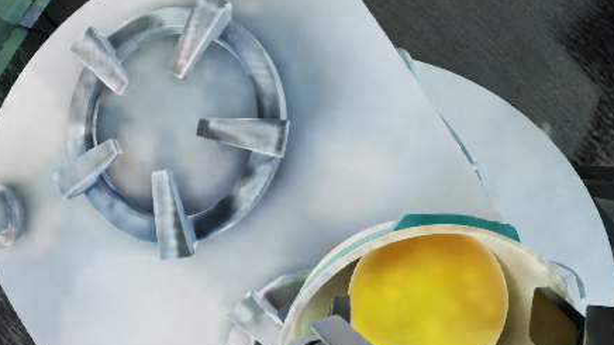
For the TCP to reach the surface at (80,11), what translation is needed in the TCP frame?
left: 20.4 centimeters, up: 14.4 centimeters, forward: 8.7 centimeters

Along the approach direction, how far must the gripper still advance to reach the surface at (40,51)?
8.6 centimeters

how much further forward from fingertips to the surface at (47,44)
8.6 centimeters

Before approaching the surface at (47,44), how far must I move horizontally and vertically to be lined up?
left: 23.0 centimeters, up: 12.7 centimeters

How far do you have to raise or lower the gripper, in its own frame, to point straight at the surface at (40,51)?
up: 12.3 centimeters

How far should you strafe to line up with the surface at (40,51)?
left: 23.6 centimeters

